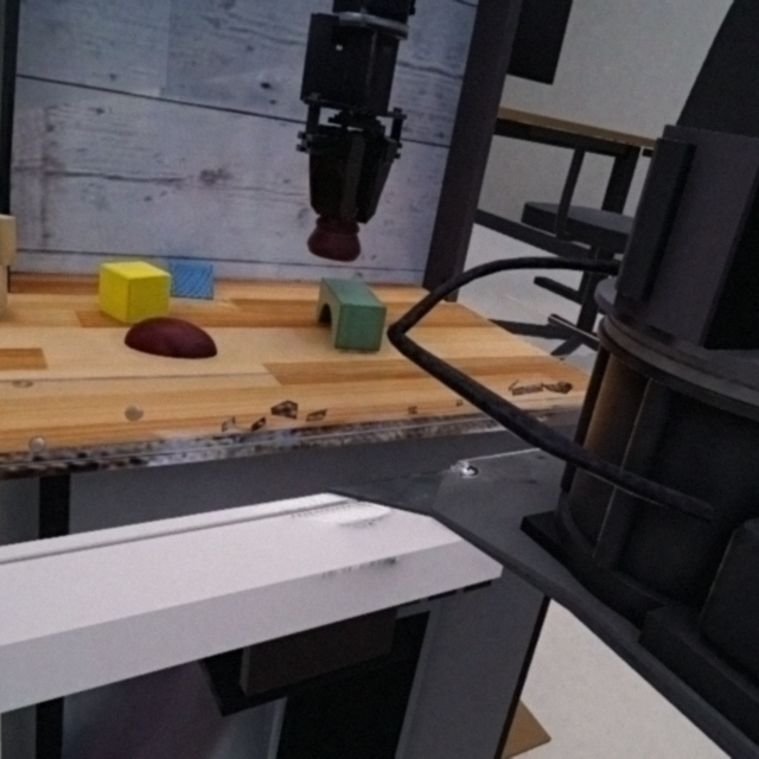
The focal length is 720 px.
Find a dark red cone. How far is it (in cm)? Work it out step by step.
Location: (336, 246)
Edge pixels: (309, 236), (359, 231)
Apparent span = √((359 − 309)² + (236 − 231)²) = 50 px
Actual span ≈ 3.1 cm
Depth = focal length × actual span / apparent span = 720 × 3.1 / 50 = 44.6 cm
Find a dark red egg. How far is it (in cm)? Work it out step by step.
Location: (174, 343)
Edge pixels: (128, 332), (214, 342)
Apparent span = √((214 − 128)² + (342 − 332)²) = 87 px
Actual span ≈ 4.6 cm
Depth = focal length × actual span / apparent span = 720 × 4.6 / 87 = 38.1 cm
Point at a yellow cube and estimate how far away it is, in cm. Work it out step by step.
Location: (132, 288)
Edge pixels: (99, 292), (169, 292)
Apparent span = 169 − 99 = 70 px
Actual span ≈ 4.0 cm
Depth = focal length × actual span / apparent span = 720 × 4.0 / 70 = 41.1 cm
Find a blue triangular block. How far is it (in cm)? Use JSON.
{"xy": [198, 274], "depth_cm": 49.7}
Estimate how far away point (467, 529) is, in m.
0.233
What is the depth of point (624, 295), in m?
0.187
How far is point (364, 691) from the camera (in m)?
0.444
